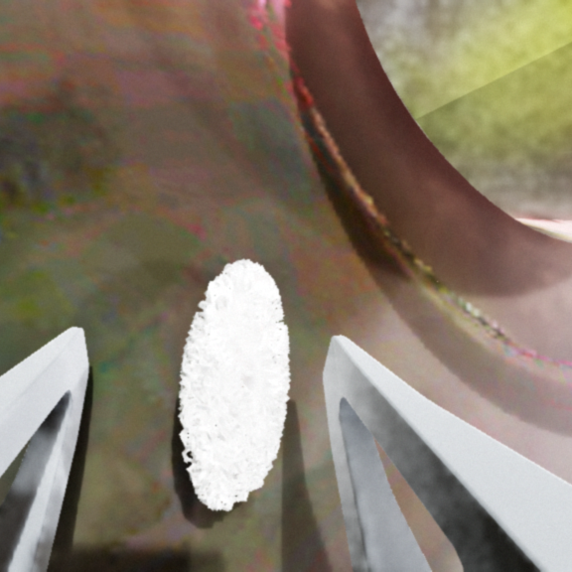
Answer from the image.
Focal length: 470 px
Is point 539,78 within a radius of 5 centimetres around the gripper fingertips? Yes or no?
No.
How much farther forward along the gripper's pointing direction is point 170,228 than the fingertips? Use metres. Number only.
0.044
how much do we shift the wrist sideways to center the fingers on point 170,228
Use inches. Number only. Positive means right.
-0.5
